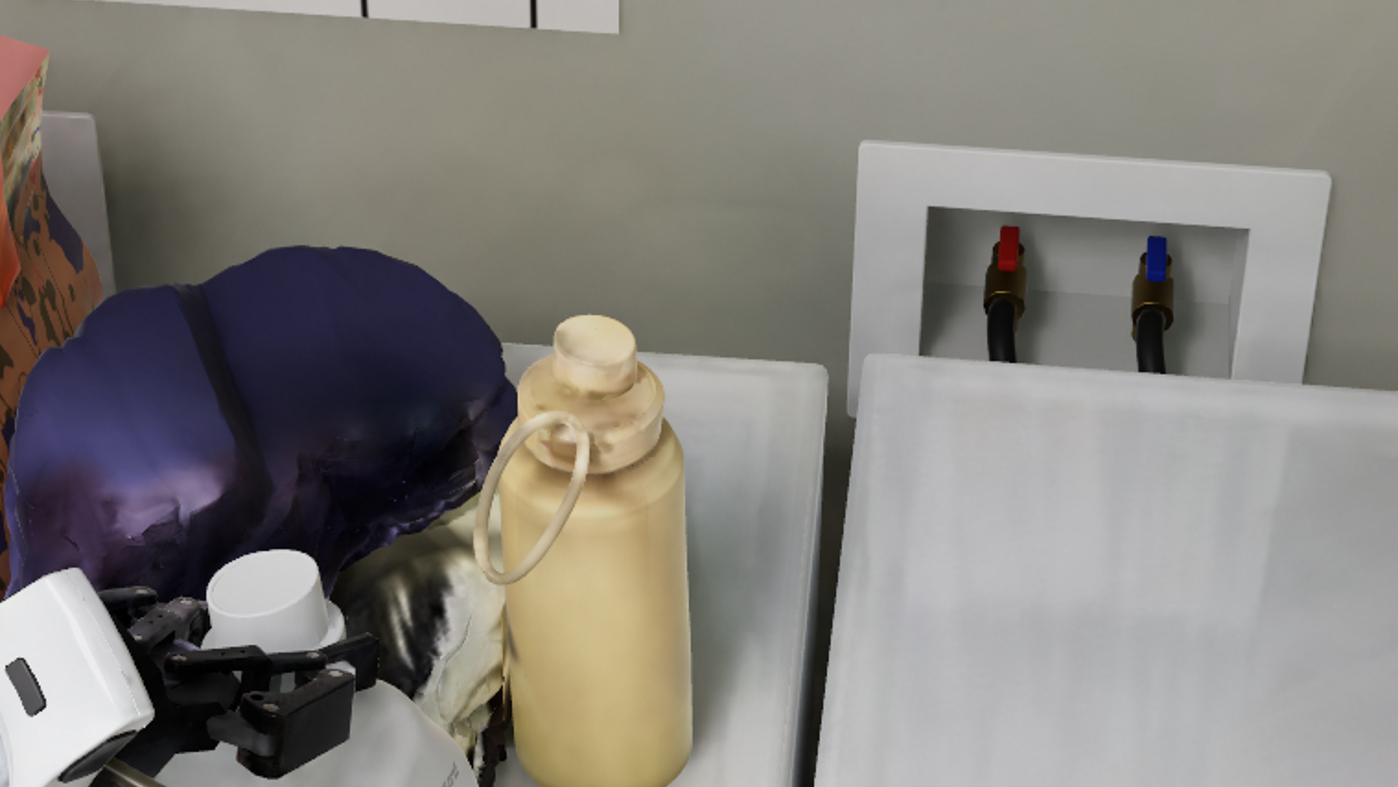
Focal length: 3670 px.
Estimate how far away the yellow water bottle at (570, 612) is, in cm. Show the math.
Actual size ≈ 8.9 cm
Opposite edges: (506, 615), (688, 609)
Apparent size = √((688 − 506)² + (615 − 609)²) = 182 px
Distance from the camera = focal length × actual size ÷ apparent size = 3670 × 8.9 ÷ 182 = 179.5 cm
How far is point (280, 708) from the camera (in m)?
1.394
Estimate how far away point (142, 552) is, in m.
1.727
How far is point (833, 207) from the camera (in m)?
2.216
